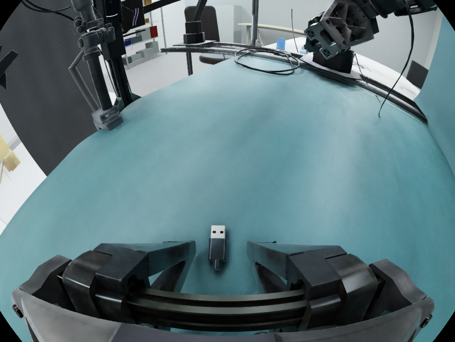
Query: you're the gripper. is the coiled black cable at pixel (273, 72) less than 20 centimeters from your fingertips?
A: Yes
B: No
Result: B
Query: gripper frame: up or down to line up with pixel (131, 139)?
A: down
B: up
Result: B
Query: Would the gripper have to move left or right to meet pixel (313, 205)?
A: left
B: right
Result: B
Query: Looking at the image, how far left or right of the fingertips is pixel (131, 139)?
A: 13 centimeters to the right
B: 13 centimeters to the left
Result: B
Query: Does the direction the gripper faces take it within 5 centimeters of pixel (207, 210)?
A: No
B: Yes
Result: B
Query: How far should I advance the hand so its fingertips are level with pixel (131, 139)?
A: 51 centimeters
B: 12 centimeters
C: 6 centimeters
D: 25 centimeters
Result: B
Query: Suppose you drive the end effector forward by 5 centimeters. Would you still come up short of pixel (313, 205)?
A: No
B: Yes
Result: A
